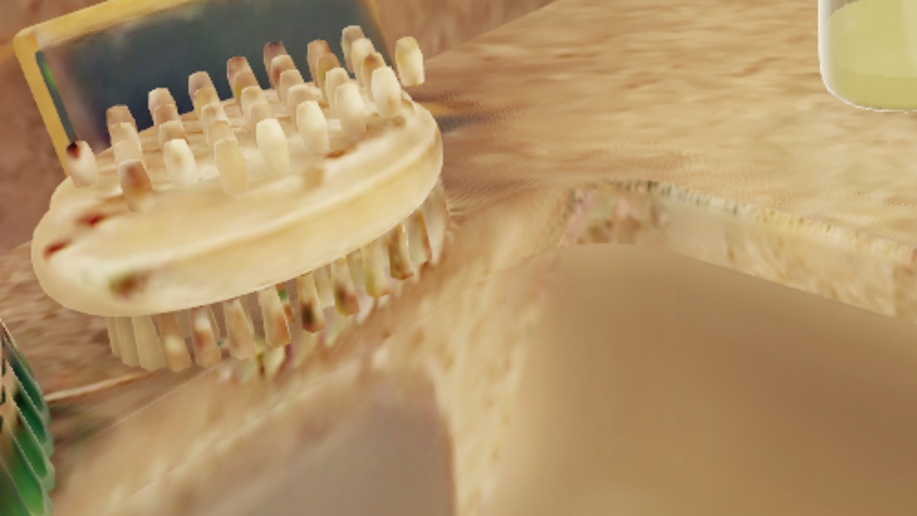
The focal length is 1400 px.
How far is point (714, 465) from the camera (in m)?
0.421
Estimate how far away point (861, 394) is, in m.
0.374
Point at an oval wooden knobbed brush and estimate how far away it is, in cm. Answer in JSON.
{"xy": [233, 191], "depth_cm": 30.8}
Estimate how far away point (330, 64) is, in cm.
34.5
